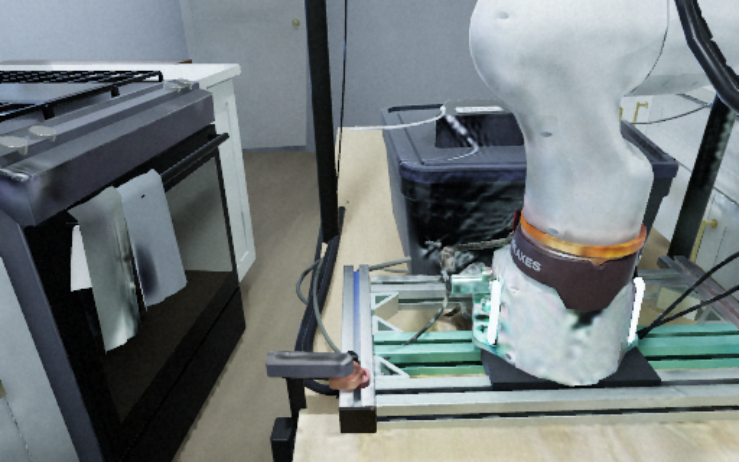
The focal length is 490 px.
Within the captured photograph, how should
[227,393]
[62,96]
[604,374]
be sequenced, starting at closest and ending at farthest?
[604,374] < [62,96] < [227,393]

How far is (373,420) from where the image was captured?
19.78 inches

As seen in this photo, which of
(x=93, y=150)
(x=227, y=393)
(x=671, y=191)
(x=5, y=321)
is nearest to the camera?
(x=5, y=321)

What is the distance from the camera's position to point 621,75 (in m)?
0.382

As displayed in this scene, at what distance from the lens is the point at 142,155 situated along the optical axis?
1121 mm

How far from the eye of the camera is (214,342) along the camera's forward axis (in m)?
1.549

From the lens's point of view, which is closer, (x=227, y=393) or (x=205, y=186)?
(x=205, y=186)

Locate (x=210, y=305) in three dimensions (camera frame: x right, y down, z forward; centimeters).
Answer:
(-48.6, 22.7, 150.8)

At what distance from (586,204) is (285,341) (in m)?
1.514

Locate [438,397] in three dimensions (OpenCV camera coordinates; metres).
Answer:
(0.070, 0.171, 0.506)

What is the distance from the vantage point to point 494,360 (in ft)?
1.778

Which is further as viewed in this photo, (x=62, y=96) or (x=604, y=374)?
(x=62, y=96)

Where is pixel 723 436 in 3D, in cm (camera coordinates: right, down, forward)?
(35.7, 20.7, 49.8)

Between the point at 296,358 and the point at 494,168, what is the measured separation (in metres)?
0.332

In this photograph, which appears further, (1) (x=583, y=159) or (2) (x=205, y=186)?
(2) (x=205, y=186)

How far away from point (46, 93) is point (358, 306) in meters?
0.920

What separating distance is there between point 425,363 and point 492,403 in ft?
0.351

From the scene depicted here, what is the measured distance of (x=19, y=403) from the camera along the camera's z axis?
0.887 meters

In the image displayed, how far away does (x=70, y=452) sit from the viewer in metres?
1.021

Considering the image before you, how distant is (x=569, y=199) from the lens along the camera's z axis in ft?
1.453

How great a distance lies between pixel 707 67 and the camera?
247 millimetres

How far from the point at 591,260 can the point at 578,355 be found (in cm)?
10.7

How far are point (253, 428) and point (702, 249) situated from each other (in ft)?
4.236
